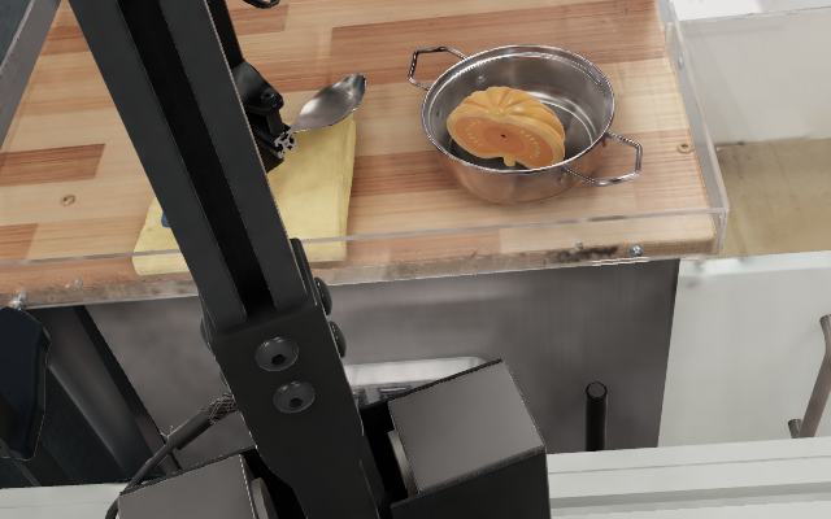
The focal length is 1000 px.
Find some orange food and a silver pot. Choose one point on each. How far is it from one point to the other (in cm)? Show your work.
Orange food: pixel (520, 129), depth ≈ 48.4 cm
Silver pot: pixel (517, 183), depth ≈ 48.6 cm
Gap across the image ≈ 2.6 cm
Depth gap = 48.6 - 48.4 = 0.2 cm
Distance = √(gap across the image² + depth gap²) = √(2.6² + 0.2²) = 2.6 cm
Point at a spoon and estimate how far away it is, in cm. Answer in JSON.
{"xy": [320, 110], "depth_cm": 53.3}
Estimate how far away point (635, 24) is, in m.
0.585
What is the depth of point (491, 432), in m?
0.254
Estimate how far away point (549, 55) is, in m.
0.534
